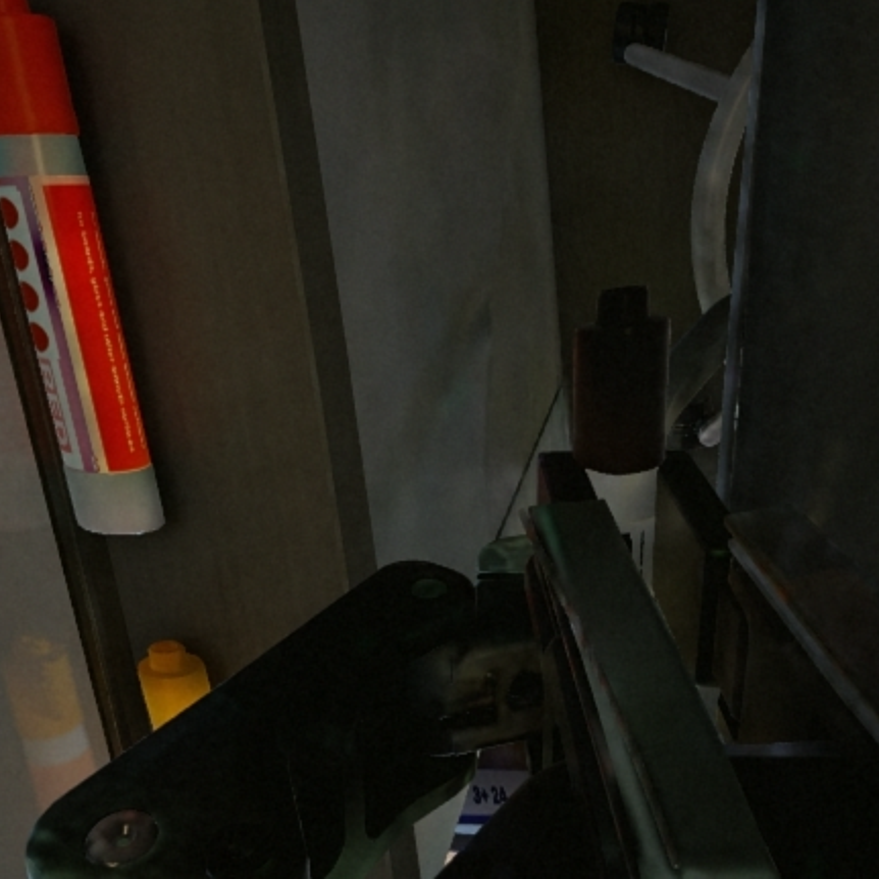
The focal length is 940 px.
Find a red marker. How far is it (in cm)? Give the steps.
Location: (107, 486)
Endpoints: (30, 134), (127, 534)
Span in the image = √((127 − 30)² + (534 − 134)²) = 412 px
True span ≈ 9.6 cm
Depth = focal length × true span ÷ span in the image = 940 × 9.6 ÷ 412 = 21.9 cm
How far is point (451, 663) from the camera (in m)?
0.113
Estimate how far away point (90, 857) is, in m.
0.077
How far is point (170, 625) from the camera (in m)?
0.258
